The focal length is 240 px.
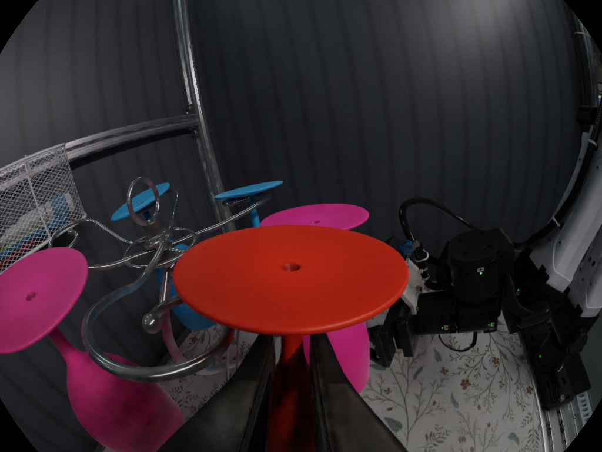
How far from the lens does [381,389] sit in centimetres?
30.5

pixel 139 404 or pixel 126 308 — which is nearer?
pixel 139 404

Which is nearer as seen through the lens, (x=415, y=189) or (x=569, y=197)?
(x=569, y=197)

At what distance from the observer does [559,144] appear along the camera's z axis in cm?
29.8

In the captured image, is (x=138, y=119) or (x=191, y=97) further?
(x=191, y=97)

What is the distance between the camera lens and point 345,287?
0.060 meters

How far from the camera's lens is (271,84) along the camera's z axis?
1.521ft

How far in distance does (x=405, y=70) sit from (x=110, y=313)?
0.739m

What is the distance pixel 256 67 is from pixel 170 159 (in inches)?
11.46

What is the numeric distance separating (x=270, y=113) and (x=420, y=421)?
64.8cm

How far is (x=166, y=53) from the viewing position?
0.418m

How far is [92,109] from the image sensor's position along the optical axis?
27.8 centimetres

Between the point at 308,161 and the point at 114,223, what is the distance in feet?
1.410

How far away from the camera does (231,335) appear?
0.064 metres

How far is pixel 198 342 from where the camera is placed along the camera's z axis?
1.474 ft

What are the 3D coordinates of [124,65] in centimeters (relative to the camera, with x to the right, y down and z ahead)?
(-36.6, -33.2, 31.8)

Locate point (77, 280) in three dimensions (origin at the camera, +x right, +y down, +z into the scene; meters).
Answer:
(-0.097, 0.024, 0.070)
